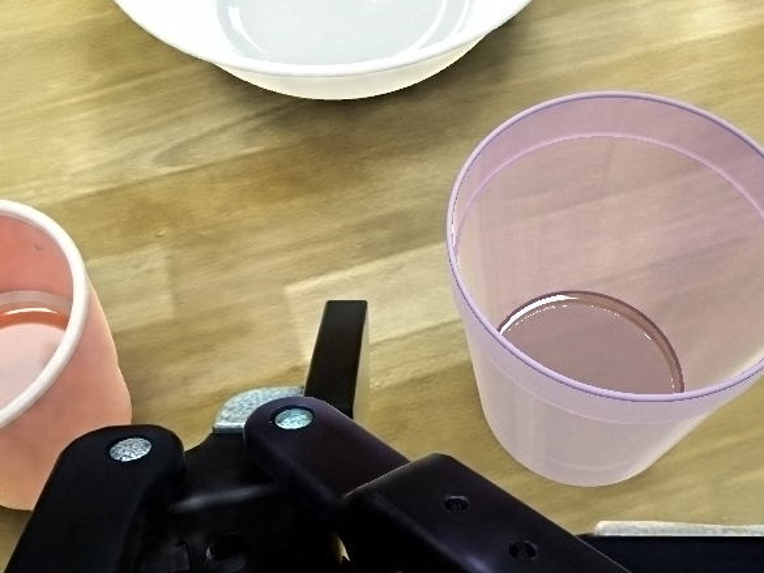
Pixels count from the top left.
the purple cup fingertip range - 3.6 inches
the spot at (666,45) fingertip range - 7.3 inches
